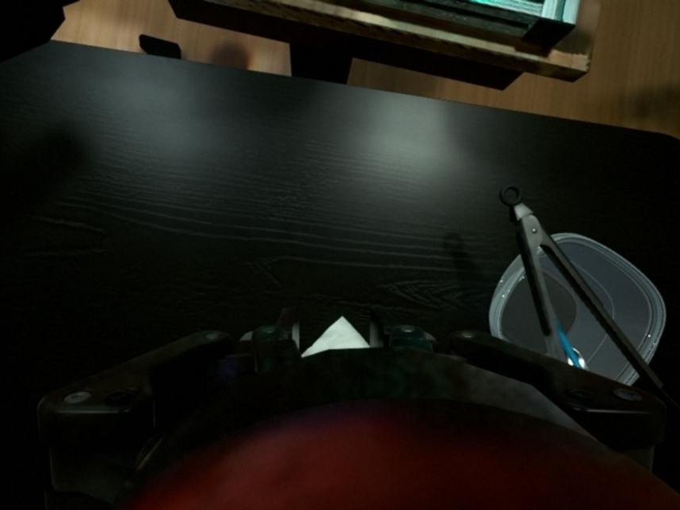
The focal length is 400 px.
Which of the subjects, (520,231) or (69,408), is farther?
(520,231)

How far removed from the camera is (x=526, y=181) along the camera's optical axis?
0.52 metres

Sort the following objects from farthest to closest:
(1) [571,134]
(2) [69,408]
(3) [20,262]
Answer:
1. (1) [571,134]
2. (3) [20,262]
3. (2) [69,408]

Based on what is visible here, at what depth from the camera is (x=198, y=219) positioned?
48.3cm

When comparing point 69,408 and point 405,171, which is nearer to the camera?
point 69,408

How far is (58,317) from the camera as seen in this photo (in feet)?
1.52

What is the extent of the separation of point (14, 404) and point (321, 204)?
43.5cm

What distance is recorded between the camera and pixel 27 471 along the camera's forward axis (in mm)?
456

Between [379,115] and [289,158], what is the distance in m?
0.12

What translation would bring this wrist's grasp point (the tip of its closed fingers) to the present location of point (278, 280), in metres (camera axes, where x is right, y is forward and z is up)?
(-0.072, 0.304, 0.002)

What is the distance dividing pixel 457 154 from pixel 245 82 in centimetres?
27.8

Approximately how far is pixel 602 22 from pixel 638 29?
115mm

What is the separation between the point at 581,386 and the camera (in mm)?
97

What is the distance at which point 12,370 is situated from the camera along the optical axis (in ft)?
1.50

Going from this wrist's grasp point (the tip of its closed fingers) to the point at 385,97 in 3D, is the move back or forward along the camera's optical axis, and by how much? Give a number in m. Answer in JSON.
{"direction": "forward", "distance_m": 0.323}

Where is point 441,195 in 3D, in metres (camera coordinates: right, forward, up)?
(0.125, 0.512, 0.074)

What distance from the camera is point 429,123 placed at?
51.3 centimetres

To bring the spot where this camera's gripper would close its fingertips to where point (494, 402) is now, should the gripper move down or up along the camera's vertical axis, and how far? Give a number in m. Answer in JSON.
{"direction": "up", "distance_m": 0.019}

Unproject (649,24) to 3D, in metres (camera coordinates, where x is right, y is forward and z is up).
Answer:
(0.954, 1.312, 0.715)

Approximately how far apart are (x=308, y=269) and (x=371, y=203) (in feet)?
0.37

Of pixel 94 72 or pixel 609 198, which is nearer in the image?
pixel 94 72

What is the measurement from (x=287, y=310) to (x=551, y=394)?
107 millimetres

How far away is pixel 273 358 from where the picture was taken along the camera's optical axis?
0.10 metres

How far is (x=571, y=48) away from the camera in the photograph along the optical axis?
1.562 ft

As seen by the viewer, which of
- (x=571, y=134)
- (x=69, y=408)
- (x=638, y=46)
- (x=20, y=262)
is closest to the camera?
(x=69, y=408)

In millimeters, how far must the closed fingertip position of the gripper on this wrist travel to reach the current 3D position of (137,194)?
394

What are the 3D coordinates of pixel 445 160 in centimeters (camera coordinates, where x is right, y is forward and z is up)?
(13.0, 51.4, 11.8)
